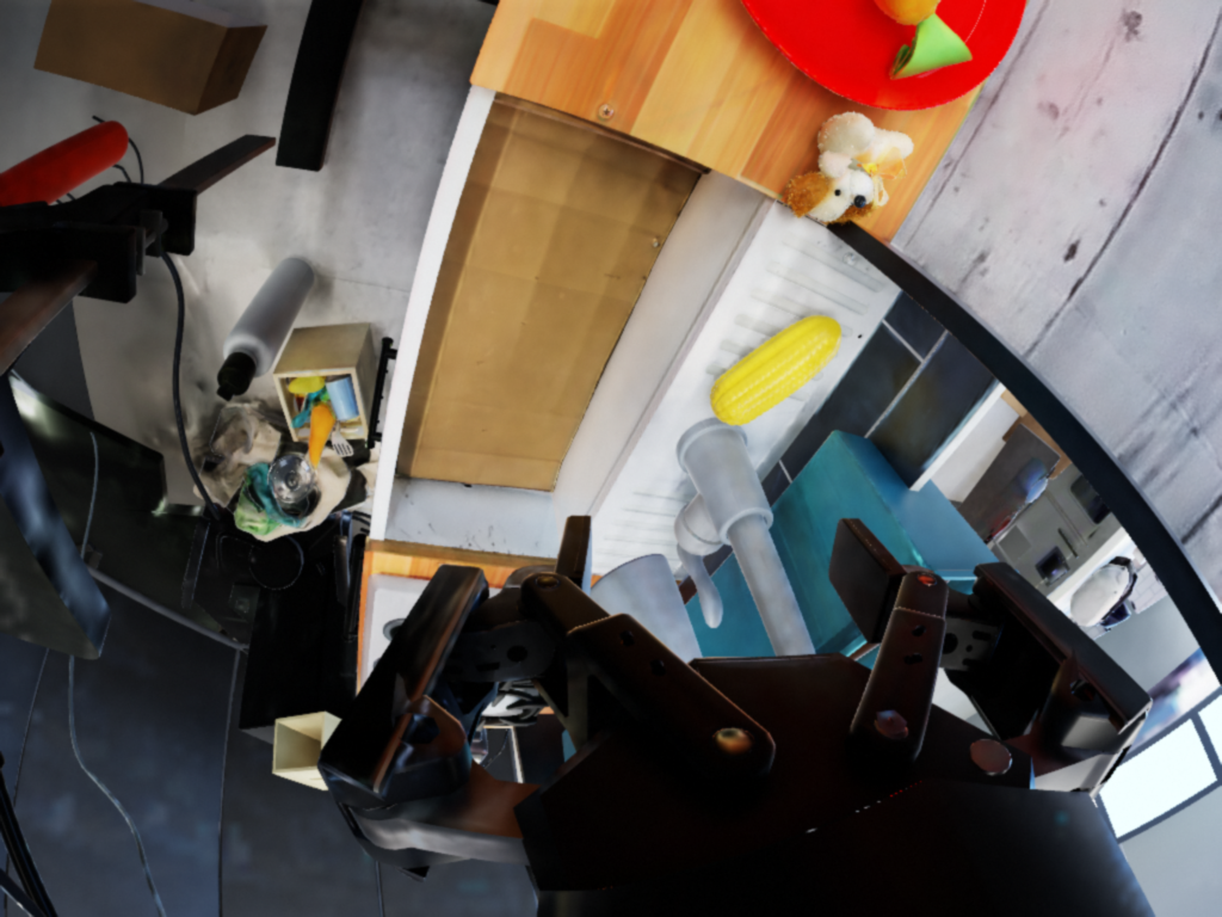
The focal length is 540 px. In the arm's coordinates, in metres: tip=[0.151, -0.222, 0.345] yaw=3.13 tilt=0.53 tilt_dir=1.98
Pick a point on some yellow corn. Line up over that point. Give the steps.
Yellow corn: at (758, 377)
Where the gripper would land: (586, 233)
Offset right in the picture ≈ 0.080 m
Offset up in the picture ≈ -0.045 m
Picture right, in the arm's axes = (cos(yaw), sin(yaw)) = (cos(3.13), sin(3.13)) = (-1.000, 0.012)
Picture up, in the arm's axes = (-sin(yaw), cos(yaw)) = (-0.012, -1.000)
Move = offset right × picture right + offset up × picture up = 0.080 × (-1.000, 0.012) + (-0.045) × (-0.012, -1.000) = (-0.079, 0.046) m
Goal = tip + move = (0.151, -0.222) + (-0.079, 0.046) = (0.072, -0.176) m
Length of the move = √((-0.079)² + 0.046²) = 0.091 m
Lined up to begin with (within 0.02 m)? 0.091 ≥ 0.02, so no
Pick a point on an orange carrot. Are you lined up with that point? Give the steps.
Orange carrot: at (934, 49)
Where the gripper would land: (586, 233)
Offset right in the picture ≈ 0.142 m
Offset up in the picture ≈ 0.151 m
Picture right, in the arm's axes = (cos(yaw), sin(yaw)) = (cos(3.13), sin(3.13)) = (-1.000, 0.012)
Picture up, in the arm's axes = (-sin(yaw), cos(yaw)) = (-0.012, -1.000)
Move = offset right × picture right + offset up × picture up = 0.142 × (-1.000, 0.012) + 0.151 × (-0.012, -1.000) = (-0.144, -0.149) m
Goal = tip + move = (0.151, -0.222) + (-0.144, -0.149) = (0.007, -0.371) m
Length of the move = √((-0.144)² + (-0.149)²) = 0.207 m
Lined up (within 0.02 m)? 0.207 ≥ 0.02, so no
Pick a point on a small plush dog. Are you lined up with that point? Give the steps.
Small plush dog: at (865, 157)
Where the gripper would land: (586, 233)
Offset right in the picture ≈ 0.115 m
Offset up in the picture ≈ 0.088 m
Picture right, in the arm's axes = (cos(yaw), sin(yaw)) = (cos(3.13), sin(3.13)) = (-1.000, 0.012)
Picture up, in the arm's axes = (-sin(yaw), cos(yaw)) = (-0.012, -1.000)
Move = offset right × picture right + offset up × picture up = 0.115 × (-1.000, 0.012) + 0.088 × (-0.012, -1.000) = (-0.116, -0.087) m
Goal = tip + move = (0.151, -0.222) + (-0.116, -0.087) = (0.035, -0.309) m
Length of the move = √((-0.116)² + (-0.087)²) = 0.145 m
Lined up (within 0.02 m)? 0.145 ≥ 0.02, so no
